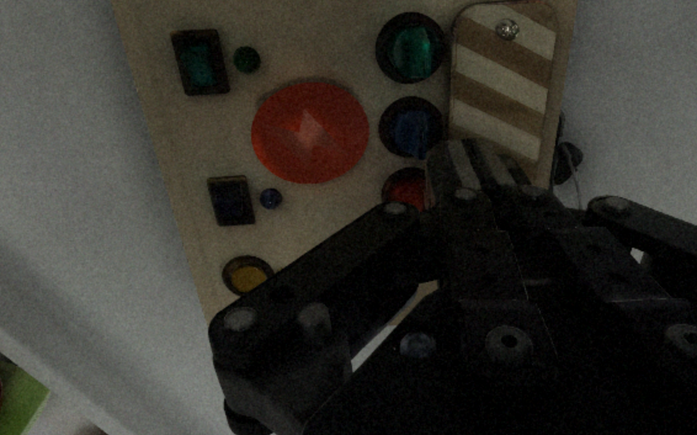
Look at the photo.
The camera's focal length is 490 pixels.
Is the surface at [131, 426] farther from the camera than the surface at [288, 44]?
Yes.
Tell me the distance between the camera and the surface at [165, 376].
30 centimeters.
From the camera's point of view, which is nearer: the surface at [301, 44] or the surface at [622, 223]?
The surface at [622, 223].
